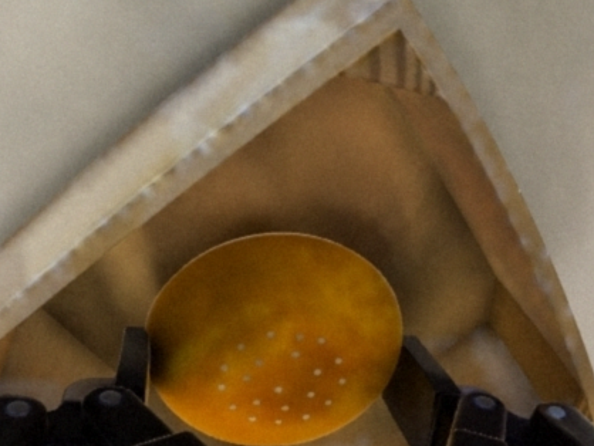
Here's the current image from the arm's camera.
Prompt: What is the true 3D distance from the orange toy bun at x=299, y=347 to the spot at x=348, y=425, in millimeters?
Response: 76 millimeters

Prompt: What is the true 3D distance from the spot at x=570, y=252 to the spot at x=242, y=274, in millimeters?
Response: 129 millimeters

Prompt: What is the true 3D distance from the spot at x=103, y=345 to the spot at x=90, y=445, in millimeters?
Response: 80 millimeters

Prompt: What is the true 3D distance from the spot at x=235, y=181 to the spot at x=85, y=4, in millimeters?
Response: 63 millimeters

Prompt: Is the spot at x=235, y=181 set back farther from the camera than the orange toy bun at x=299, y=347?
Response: Yes

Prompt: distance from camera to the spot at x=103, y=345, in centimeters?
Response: 17.9 centimeters

